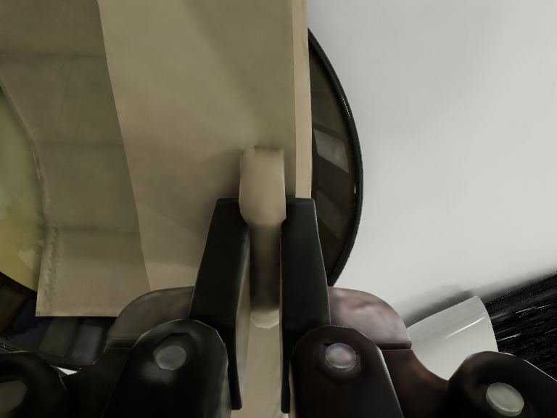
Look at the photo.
Prompt: Estimate depth: the spot at <294, 65>.
1. 7 cm
2. 13 cm
Response: 2

Prompt: Compare the depth of the spot at <429, 314> and the spot at <241, 64>. Which is farther?
1. the spot at <429, 314>
2. the spot at <241, 64>
Response: 1

Prompt: How far is the spot at <294, 65> to the spot at <429, 314>?
1. 20 cm
2. 35 cm
Response: 1

Prompt: Camera distance of the spot at <457, 239>?
1. 16 cm
2. 25 cm
Response: 2

Prompt: Compared with the spot at <417, 294>, is the spot at <277, 167> farther from the camera?
1. No
2. Yes
Response: 1

Prompt: How far is the spot at <417, 294> located from the spot at <457, 239>? Round it.
Response: 4 cm

Prompt: What is the true 3D distance from the spot at <241, 64> to the spot at <175, 241>?
1. 7 cm
2. 4 cm
3. 12 cm
Response: 2

Prompt: What is the depth value of the spot at <175, 241>?
1. 2 cm
2. 10 cm
3. 1 cm
4. 5 cm
Response: 2

